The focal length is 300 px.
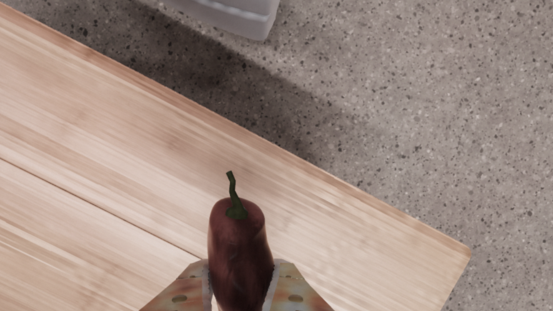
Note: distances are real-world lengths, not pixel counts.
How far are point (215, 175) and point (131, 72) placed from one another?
0.13m

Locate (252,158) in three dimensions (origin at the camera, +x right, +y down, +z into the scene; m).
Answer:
(-0.026, 0.003, 0.303)

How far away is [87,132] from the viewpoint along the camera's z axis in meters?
0.29

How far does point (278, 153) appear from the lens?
30.4 cm

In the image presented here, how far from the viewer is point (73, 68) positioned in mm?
279

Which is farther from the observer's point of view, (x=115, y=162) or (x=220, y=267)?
(x=115, y=162)

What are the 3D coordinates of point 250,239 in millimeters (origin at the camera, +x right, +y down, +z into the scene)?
(-16, 48, 169)

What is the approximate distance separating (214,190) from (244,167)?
4.0 centimetres

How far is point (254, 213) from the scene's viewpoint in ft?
0.59

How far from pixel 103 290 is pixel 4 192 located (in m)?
0.14

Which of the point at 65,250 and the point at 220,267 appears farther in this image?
the point at 65,250

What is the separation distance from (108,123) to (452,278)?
39.3 cm

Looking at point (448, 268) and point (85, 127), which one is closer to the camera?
point (85, 127)

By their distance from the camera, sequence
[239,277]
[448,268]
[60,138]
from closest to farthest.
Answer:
[239,277]
[60,138]
[448,268]

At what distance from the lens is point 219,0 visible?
0.55 meters

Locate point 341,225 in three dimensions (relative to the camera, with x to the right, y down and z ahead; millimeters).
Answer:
(66, 72, 317)

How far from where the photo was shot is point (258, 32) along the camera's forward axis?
639mm

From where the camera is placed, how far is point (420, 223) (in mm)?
324

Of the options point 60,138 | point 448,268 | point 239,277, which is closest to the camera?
point 239,277

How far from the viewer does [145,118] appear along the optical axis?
0.951 ft

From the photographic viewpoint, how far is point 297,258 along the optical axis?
316 mm

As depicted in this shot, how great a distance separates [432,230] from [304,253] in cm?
13.5

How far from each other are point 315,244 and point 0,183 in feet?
1.09
